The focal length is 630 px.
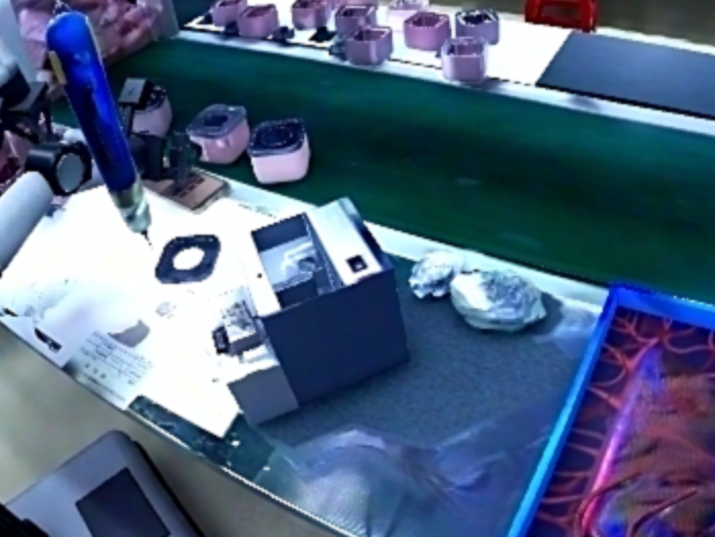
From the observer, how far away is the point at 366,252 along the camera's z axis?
0.607m

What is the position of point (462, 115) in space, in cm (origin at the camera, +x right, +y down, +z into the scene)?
(17.8, -26.3, 104.4)

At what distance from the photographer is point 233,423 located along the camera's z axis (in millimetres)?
667

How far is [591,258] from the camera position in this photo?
29.86 inches

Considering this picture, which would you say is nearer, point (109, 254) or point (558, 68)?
point (109, 254)

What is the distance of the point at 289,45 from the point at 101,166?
2.729 ft

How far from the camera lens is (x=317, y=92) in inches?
46.26

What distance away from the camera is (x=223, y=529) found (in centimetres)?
134.5

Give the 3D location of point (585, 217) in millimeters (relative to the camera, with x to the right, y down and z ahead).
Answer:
(310, -67, 814)

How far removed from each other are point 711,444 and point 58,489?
1.290 meters

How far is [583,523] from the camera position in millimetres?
483

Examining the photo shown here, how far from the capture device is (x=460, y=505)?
55.8cm

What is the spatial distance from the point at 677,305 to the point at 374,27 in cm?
89.0

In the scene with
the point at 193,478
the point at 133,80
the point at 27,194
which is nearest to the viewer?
the point at 27,194

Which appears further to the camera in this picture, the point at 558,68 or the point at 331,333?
the point at 558,68

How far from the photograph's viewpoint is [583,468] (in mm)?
520

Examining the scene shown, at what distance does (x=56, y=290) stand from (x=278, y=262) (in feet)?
1.348
